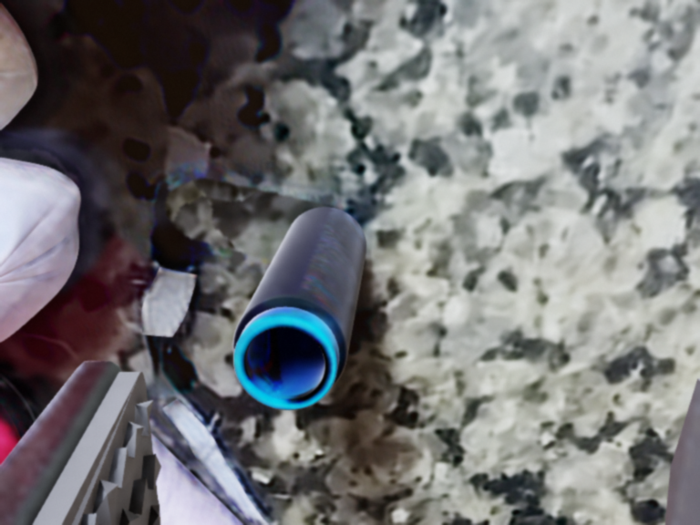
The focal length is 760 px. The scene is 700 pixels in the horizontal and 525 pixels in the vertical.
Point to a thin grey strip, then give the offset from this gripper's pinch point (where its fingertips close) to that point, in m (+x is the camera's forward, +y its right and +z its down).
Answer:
(208, 456), offset (0.103, -0.039, 0.024)

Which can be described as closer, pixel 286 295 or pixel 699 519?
pixel 699 519

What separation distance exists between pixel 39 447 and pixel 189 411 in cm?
11.8

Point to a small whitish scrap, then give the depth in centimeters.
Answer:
(163, 293), 16.6 centimeters

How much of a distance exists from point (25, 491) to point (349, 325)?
0.067 metres

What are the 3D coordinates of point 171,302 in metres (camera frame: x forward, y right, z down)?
(0.167, -0.039, 0.009)

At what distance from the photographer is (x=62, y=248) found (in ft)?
0.495

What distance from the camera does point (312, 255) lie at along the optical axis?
126mm

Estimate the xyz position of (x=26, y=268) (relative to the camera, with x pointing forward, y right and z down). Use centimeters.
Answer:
(14.4, -6.1, 0.1)

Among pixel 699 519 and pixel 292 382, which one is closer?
pixel 699 519

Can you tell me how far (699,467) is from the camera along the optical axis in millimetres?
69

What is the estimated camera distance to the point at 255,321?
106 mm

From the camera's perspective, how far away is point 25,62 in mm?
143

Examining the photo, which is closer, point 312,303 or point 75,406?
point 75,406

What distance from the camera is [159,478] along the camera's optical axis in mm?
169

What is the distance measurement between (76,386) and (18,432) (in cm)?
12.6

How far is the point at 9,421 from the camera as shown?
0.173m

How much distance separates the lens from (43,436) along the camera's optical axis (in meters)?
0.059
